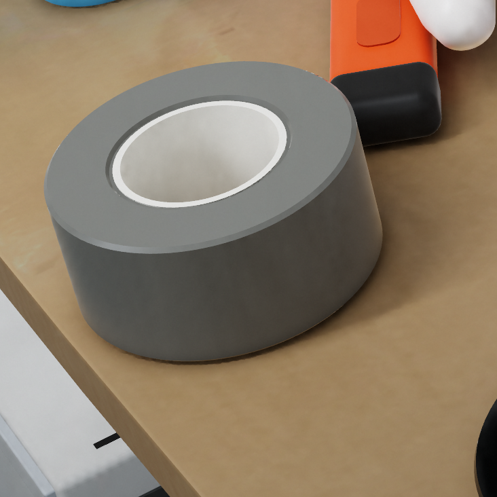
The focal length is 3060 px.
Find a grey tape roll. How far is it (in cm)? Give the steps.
Pixel: (187, 205)
Edges: (61, 250), (369, 173)
Span in pixels = sqrt((369 - 61)^2 + (250 - 173)^2) = 317 px
Physical span ≈ 11.0 cm
Depth = focal length * physical span / span in pixels = 3060 * 11.0 / 317 = 106.2 cm
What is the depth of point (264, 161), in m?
1.100
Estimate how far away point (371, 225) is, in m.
1.073
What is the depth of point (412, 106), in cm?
112.7
